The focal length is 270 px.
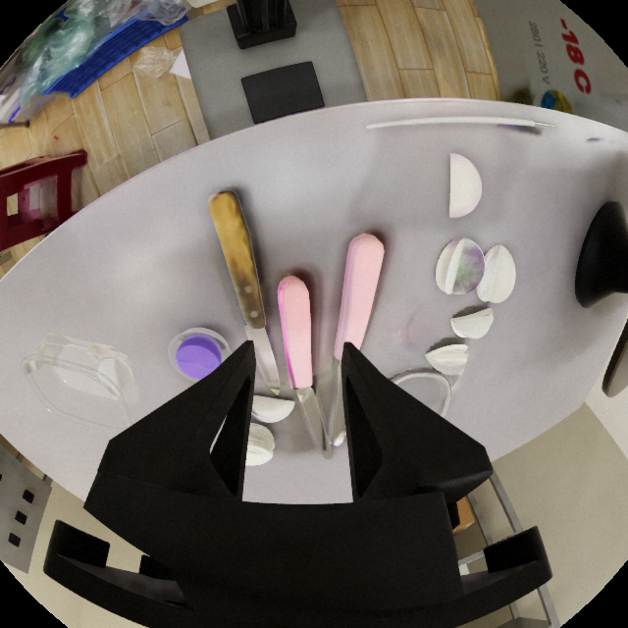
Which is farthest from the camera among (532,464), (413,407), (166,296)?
(532,464)

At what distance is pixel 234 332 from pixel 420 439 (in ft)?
0.65

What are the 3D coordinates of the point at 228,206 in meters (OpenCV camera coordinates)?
(-0.055, -0.069, 0.162)

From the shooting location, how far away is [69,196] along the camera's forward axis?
26.83 inches

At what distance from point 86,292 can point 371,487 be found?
26.0cm

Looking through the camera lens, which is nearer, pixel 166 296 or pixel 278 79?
pixel 166 296

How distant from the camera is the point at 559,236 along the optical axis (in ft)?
0.69

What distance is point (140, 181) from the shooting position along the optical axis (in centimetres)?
15.2

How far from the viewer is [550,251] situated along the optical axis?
218mm

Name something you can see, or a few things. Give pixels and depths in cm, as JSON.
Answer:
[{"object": "clear box", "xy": [95, 371], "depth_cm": 18.5}, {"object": "pink handled utensil", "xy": [362, 263], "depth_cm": 19.1}, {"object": "red stool", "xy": [43, 167], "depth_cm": 49.1}, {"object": "thin white stick", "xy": [387, 124], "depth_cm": 14.9}, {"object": "wooden handled knife", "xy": [234, 221], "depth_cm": 16.7}]

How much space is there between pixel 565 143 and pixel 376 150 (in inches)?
8.65

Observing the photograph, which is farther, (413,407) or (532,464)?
(532,464)

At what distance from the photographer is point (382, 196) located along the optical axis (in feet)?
0.59

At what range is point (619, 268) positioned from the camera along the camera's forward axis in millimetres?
187

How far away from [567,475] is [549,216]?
1.68 m

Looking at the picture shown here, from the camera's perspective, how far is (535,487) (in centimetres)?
92.3

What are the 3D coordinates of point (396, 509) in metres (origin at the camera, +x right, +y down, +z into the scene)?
(0.014, 0.034, 0.037)

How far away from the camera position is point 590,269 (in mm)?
219
